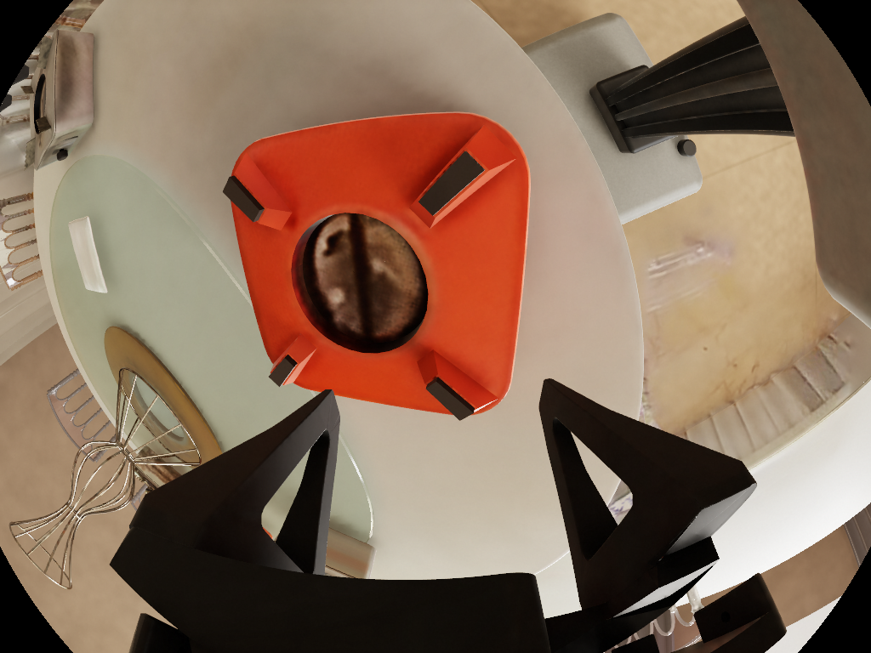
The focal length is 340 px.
**What planar nudge makes the fingers point straight at the orange stove at column 401, row 218?
A) 1.5 centimeters to the left, 5.0 centimeters down
B) 1.5 centimeters to the left, 5.0 centimeters up**
B

**Lateral offset, tool tip to the spot at column 623, row 261?
A) 13.0 centimeters to the left
B) 13.0 centimeters to the right**
B

**From the wrist camera view, how far is the spot at column 315, row 162 from the fingertips?
A) 8.0 centimeters
B) 12.9 centimeters**
B

**Lateral offset, tool tip to the spot at column 198, row 134?
A) 21.3 centimeters to the right
B) 21.3 centimeters to the left**
B

**Forward distance along the gripper's pointing direction, fingertips to the orange stove at column 401, row 218?
A) 9.6 centimeters
B) 6.7 centimeters**
B

**Teleop check: in the wrist view, should I jog up or down to line up with the spot at column 623, row 261, and how far?**
2.0 centimeters up.

